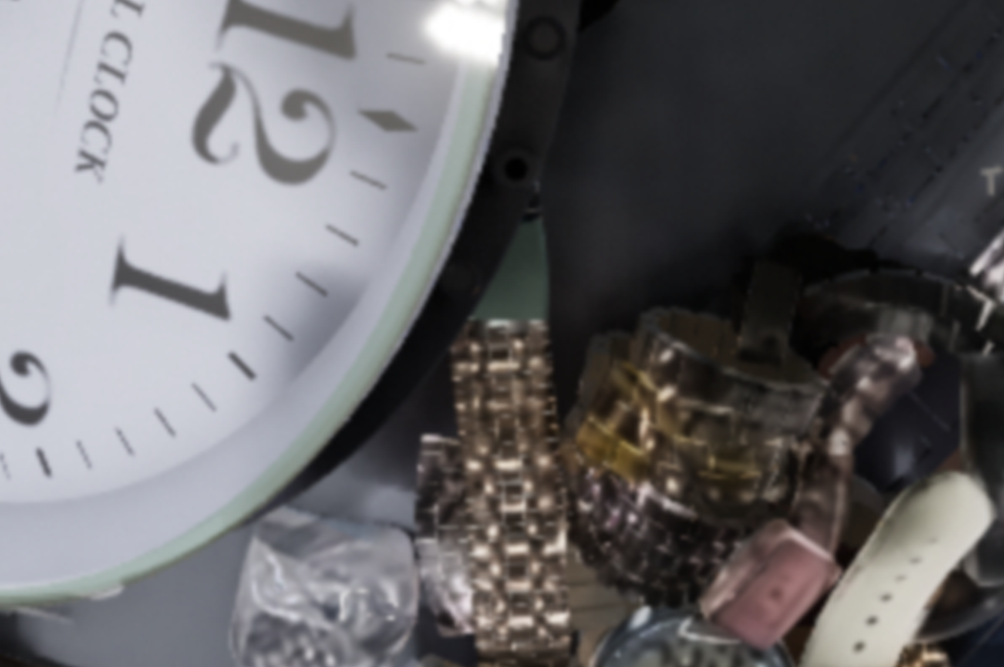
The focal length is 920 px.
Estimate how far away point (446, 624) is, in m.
0.173
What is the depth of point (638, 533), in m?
0.156
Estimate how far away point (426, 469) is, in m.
0.168
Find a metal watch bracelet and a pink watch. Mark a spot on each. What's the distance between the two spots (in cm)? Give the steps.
Metal watch bracelet: pixel (507, 442), depth ≈ 16.2 cm
Pink watch: pixel (820, 517), depth ≈ 15.4 cm
Difference across the image ≈ 5.7 cm
Depth difference = 16.2 - 15.4 = 0.8 cm
Straight-line distance = sqrt(difference across the image^2 + depth difference^2) = sqrt(5.7^2 + 0.8^2) = 5.8 cm
